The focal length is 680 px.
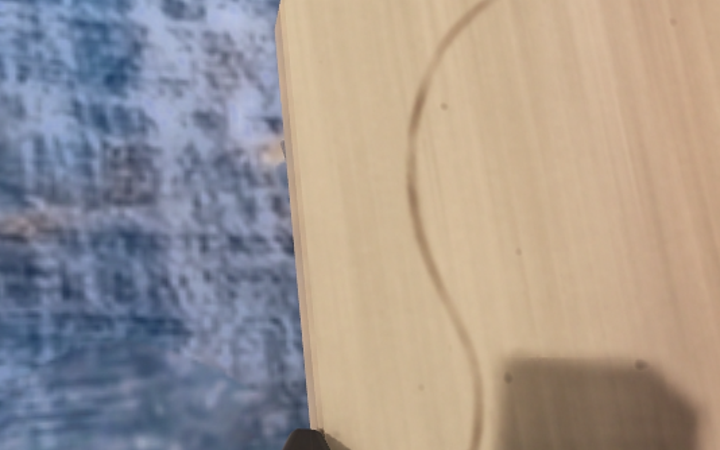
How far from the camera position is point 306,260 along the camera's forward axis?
112 millimetres

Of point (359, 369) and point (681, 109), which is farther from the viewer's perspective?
point (681, 109)

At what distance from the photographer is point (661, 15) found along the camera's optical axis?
0.136 metres

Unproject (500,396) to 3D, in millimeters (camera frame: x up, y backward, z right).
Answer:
(-29, -114, 23)

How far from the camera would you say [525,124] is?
12.5 cm

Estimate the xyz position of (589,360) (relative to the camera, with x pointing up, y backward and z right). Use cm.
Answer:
(-2.3, -11.9, 3.9)

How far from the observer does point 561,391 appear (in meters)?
0.117

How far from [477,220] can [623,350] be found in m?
0.034

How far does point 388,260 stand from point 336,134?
0.077 ft

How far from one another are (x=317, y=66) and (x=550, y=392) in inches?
2.69

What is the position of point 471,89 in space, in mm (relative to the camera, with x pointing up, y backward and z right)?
(24, -124, 20)

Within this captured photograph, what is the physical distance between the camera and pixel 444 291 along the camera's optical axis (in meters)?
0.116

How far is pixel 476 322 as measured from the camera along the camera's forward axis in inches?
4.56

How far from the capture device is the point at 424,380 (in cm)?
11.2

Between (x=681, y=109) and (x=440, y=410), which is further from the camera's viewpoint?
(x=681, y=109)

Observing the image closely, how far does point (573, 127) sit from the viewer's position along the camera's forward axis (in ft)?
0.417

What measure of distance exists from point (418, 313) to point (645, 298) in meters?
0.041

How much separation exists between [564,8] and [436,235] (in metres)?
0.051

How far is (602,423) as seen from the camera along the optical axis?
4.62 inches

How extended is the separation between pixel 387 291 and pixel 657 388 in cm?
5.0
